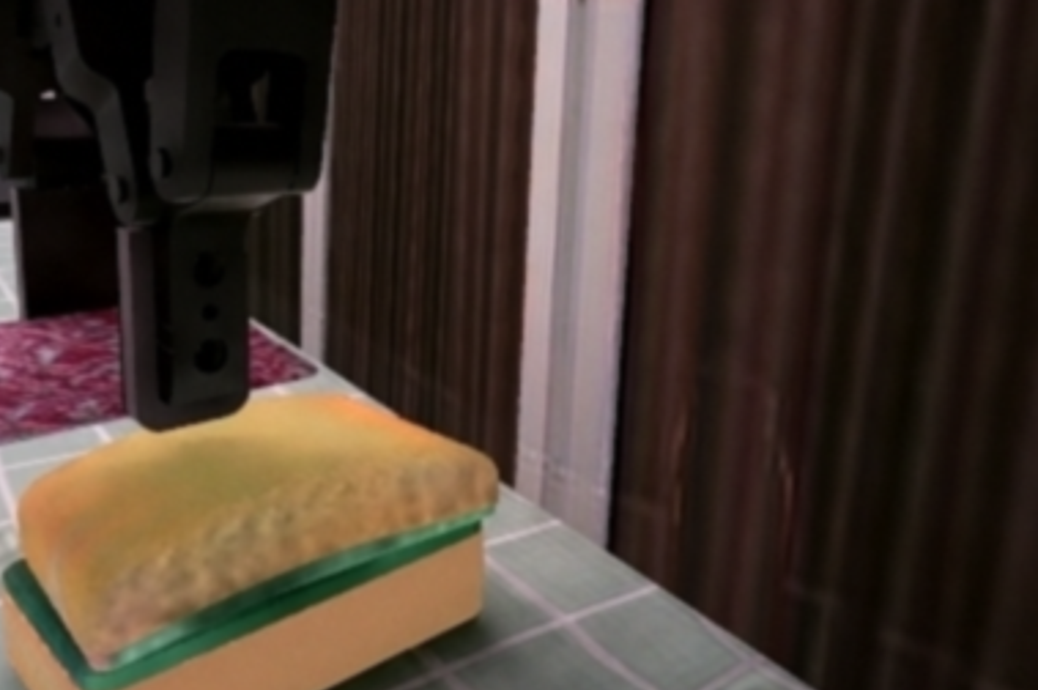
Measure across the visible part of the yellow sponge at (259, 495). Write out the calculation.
Real size ≈ 9.4 cm
Edge pixels: (41, 585), (424, 428)
Size in pixels = √((424 - 41)² + (585 - 428)²) = 414 px
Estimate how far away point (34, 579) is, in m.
0.225
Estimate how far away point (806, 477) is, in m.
0.413
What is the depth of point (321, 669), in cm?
22.3
